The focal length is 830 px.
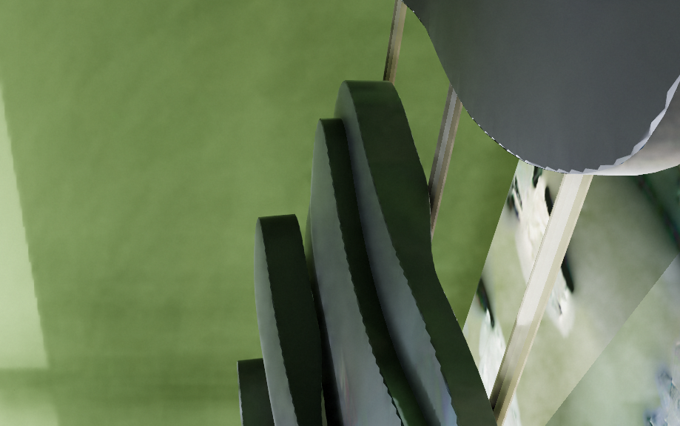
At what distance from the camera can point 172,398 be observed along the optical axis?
4.211ft

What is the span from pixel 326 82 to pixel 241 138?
4.93 inches

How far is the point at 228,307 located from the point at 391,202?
0.949m

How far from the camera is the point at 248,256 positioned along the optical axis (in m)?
1.118

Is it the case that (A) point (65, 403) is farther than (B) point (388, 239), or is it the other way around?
(A) point (65, 403)

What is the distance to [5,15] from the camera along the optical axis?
0.875 meters

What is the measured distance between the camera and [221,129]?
0.989 meters

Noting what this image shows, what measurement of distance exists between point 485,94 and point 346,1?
761 mm

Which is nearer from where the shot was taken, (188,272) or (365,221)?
(365,221)

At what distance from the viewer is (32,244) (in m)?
1.069

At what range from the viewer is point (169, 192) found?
1.039 meters

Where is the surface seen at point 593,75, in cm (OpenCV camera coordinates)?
(3.7, -2.0, 12.3)

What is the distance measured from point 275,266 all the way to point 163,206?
714mm

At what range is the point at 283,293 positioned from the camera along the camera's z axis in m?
0.358

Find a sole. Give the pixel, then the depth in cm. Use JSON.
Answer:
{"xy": [361, 343], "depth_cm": 24.4}

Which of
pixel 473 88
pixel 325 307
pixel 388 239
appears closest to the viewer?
pixel 473 88

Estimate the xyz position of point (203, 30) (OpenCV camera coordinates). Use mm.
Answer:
(-150, -199, 909)

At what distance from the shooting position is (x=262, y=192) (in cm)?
105.3
